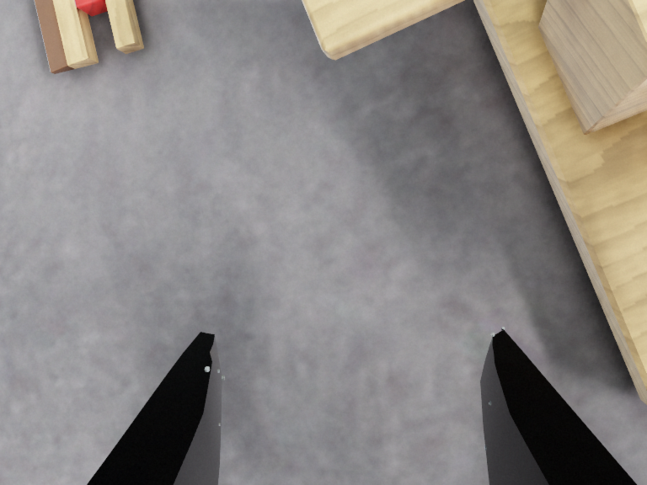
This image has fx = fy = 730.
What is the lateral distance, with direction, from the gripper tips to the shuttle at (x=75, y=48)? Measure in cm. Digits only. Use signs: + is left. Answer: 5.9
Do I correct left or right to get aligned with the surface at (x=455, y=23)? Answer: right
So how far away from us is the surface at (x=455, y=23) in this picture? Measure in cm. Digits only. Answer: 15.4
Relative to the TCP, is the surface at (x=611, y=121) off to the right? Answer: yes
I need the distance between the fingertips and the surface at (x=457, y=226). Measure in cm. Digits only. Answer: 5.7
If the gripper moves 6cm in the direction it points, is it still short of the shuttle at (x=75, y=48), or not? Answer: yes
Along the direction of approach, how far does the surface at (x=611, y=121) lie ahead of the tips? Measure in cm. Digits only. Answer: 4.0
